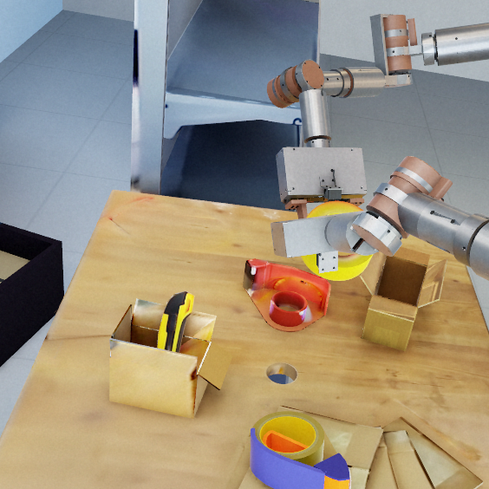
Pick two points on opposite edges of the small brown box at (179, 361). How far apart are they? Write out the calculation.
Real size ≈ 17.0 cm
Opposite edges: (110, 347), (226, 371)
Apparent size = √((226 − 110)² + (371 − 347)²) = 118 px
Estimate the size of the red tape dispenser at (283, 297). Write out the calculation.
Real size ≈ 15.9 cm
Opposite edges: (244, 289), (326, 307)
Apparent size = √((326 − 244)² + (307 − 289)²) = 84 px
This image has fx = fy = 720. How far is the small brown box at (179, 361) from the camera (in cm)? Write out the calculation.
Depth = focal length × real size ÷ apparent size = 720 × 17.0 ÷ 118 = 103.7 cm
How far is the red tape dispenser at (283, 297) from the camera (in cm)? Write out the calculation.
Depth = focal length × real size ÷ apparent size = 720 × 15.9 ÷ 84 = 136.3 cm
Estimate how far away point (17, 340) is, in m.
2.212
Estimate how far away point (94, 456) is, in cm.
98.7
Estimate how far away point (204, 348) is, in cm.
110.0
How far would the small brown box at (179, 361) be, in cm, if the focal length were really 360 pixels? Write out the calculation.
Depth = focal length × real size ÷ apparent size = 360 × 17.0 ÷ 118 = 51.9 cm
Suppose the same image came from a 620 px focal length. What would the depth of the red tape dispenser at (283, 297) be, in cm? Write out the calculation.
Depth = focal length × real size ÷ apparent size = 620 × 15.9 ÷ 84 = 117.4 cm
